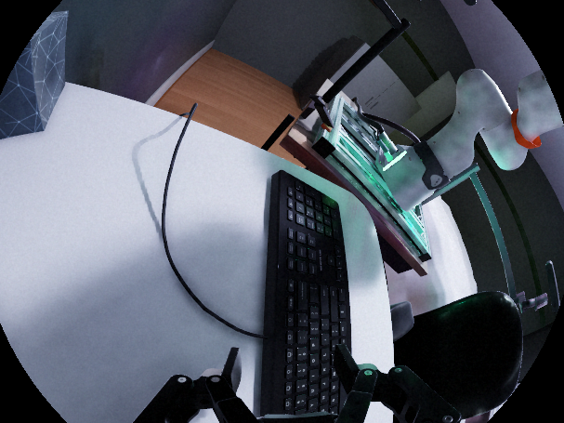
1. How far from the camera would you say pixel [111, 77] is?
43.2 cm
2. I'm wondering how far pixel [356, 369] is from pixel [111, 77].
91.8 cm
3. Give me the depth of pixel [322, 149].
40.1 cm
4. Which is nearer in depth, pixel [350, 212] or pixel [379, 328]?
pixel [379, 328]
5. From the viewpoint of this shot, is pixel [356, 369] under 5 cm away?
no
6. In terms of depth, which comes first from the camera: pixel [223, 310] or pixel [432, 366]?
pixel [223, 310]
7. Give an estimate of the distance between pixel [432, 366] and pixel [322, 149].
81.7 cm
